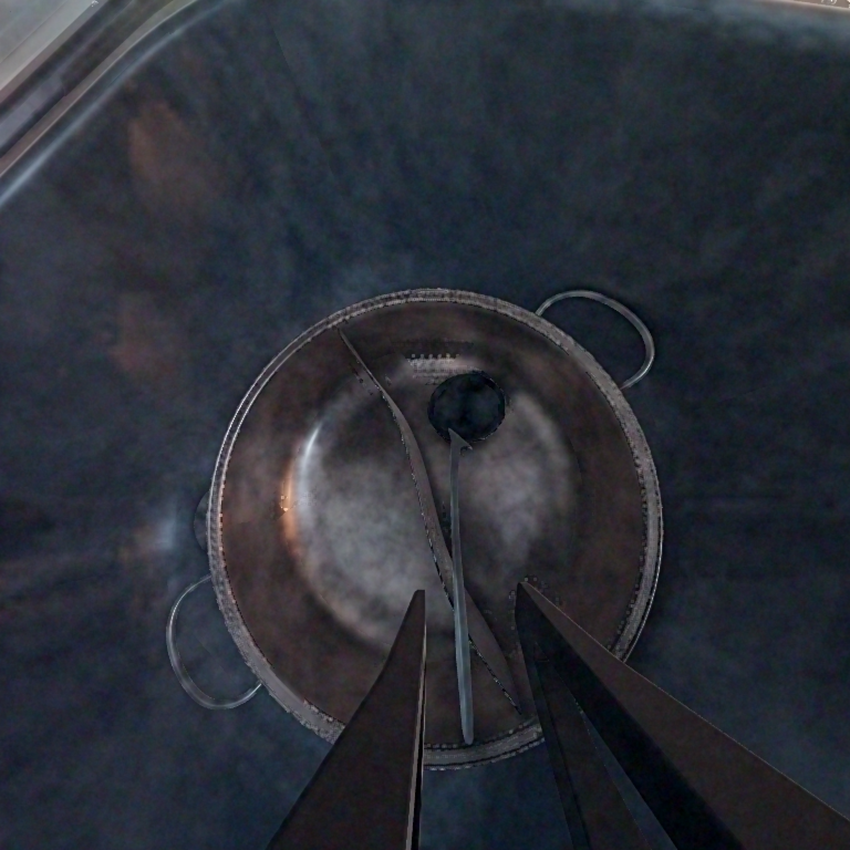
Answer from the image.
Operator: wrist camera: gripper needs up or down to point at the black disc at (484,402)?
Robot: up
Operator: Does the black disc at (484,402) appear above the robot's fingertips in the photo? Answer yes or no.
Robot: yes
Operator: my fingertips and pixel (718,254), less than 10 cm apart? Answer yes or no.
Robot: no
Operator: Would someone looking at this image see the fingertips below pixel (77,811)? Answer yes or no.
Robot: no
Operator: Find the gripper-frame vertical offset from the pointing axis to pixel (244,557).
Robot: 7.4 cm down
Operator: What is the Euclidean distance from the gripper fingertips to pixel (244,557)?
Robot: 19.9 cm
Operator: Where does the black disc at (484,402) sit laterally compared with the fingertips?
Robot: 4.1 cm to the right
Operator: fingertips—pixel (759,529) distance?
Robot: 16.1 cm
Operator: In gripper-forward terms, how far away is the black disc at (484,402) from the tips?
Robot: 18.1 cm
